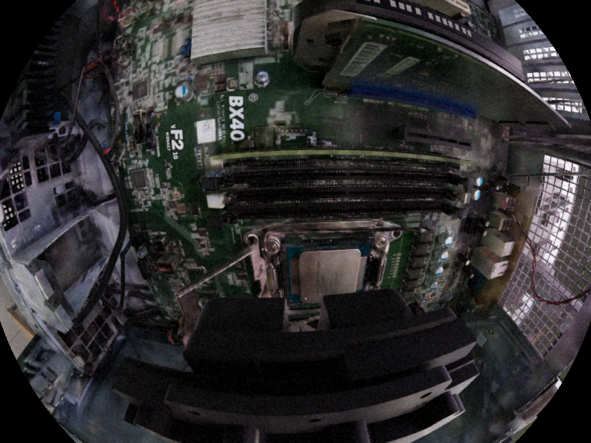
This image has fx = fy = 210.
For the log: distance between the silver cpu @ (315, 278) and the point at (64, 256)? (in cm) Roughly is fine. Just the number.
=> 20
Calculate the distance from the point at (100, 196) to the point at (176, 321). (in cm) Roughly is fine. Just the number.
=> 13
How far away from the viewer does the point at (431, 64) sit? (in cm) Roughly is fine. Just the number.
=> 5
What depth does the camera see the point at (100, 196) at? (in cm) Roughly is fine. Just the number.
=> 12
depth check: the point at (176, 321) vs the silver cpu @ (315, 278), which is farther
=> point at (176, 321)
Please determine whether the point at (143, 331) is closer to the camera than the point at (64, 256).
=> No
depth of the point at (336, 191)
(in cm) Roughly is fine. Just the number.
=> 12
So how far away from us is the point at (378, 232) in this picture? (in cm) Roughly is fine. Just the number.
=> 13
